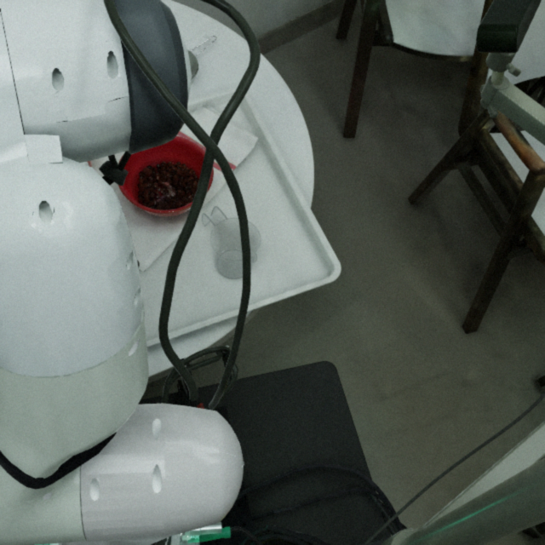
The distance from the camera to the spot at [308, 1] comes out to 2.39 m.
From where the picture was taken, the spot at [429, 209] is about 2.20 m away.
Looking through the camera, the spot at [302, 357] is about 1.93 m away.
